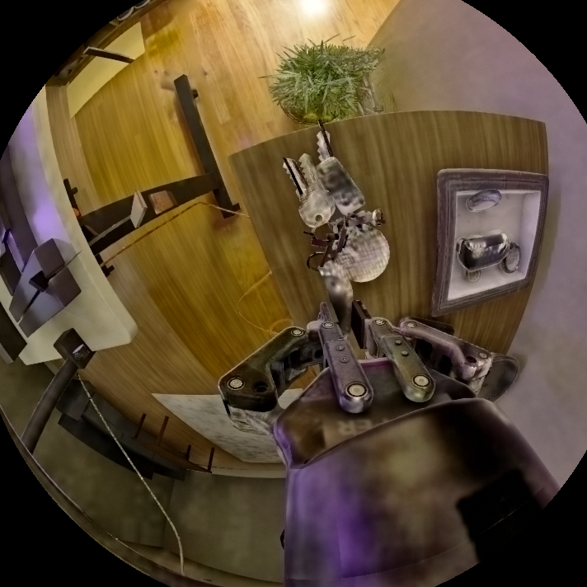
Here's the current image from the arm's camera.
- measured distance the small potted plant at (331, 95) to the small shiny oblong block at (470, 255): 498 mm.
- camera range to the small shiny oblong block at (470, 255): 164 mm.
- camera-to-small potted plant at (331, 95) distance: 387 mm.
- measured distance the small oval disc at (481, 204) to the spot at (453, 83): 306 mm.
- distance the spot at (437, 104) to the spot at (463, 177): 348 mm.
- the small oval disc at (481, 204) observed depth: 133 mm.
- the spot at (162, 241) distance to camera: 977 mm.
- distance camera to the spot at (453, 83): 188 mm.
